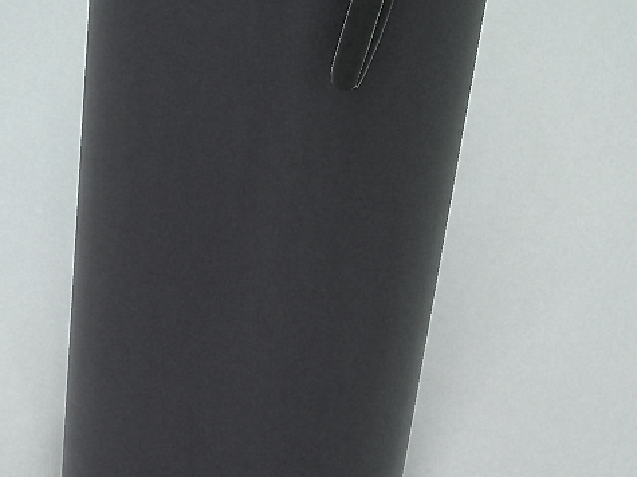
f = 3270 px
How far is the spot at pixel (441,232) from where the picture was taken? 598 millimeters
In this picture, how far from the camera is the spot at pixel (169,418)? 607 millimeters
Depth order question: does the spot at pixel (238,42) come after the spot at pixel (55,111) going away from the camera? Return a boolean. False
What's the straight distance from the spot at pixel (270,149) over to the spot at pixel (596,240)? 199 millimeters
how far past the spot at pixel (81,290) is the spot at pixel (596,240), depth-wise 125 millimeters
